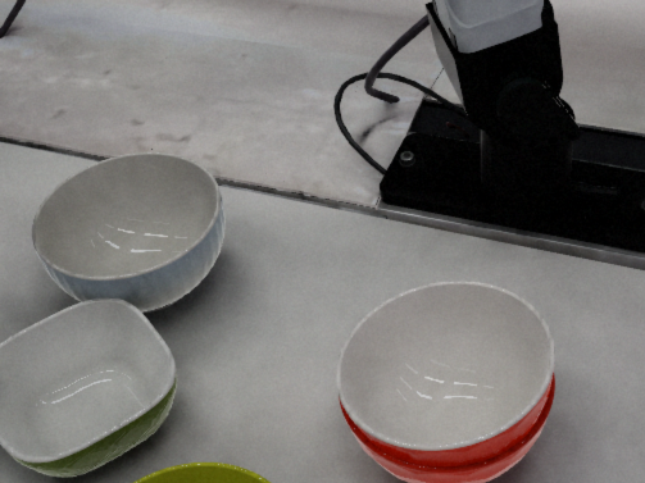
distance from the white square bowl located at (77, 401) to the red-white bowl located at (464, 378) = 233 mm
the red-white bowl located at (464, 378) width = 112 mm
